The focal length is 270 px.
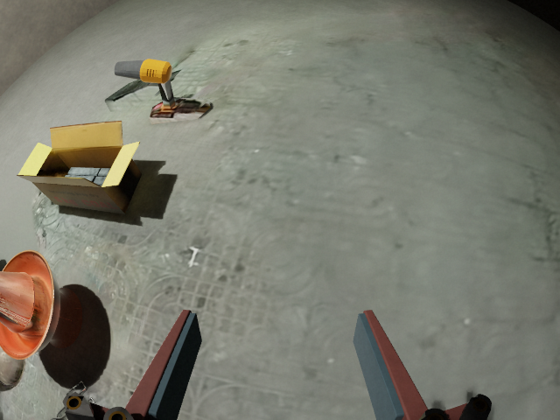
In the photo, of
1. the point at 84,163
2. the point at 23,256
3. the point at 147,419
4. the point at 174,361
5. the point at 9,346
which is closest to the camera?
the point at 147,419

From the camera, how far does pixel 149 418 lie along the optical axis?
6.4 centimetres

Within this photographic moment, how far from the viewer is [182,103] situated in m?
1.064

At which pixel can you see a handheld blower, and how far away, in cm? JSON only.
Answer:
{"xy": [164, 115], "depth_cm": 103.5}

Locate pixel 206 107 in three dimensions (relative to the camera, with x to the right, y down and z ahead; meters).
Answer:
(-0.313, -0.441, 1.084)

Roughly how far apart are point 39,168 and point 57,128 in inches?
6.76

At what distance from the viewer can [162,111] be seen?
41.24 inches

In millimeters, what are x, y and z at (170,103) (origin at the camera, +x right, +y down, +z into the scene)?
(-462, -448, 1025)

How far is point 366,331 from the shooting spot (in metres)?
0.108

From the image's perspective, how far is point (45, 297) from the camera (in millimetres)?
526

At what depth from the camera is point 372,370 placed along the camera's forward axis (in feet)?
0.308

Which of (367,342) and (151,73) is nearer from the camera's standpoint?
(367,342)

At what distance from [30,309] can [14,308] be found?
4.8cm

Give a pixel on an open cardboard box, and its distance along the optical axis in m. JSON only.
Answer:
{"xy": [79, 141], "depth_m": 0.791}

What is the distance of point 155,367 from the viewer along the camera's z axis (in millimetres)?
84

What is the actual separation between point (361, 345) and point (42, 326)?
0.821m

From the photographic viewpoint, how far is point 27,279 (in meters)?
0.495

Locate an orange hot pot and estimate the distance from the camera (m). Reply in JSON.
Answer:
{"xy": [25, 315], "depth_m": 0.443}

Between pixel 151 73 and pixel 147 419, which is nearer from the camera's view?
pixel 147 419

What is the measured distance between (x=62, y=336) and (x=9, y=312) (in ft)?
0.757
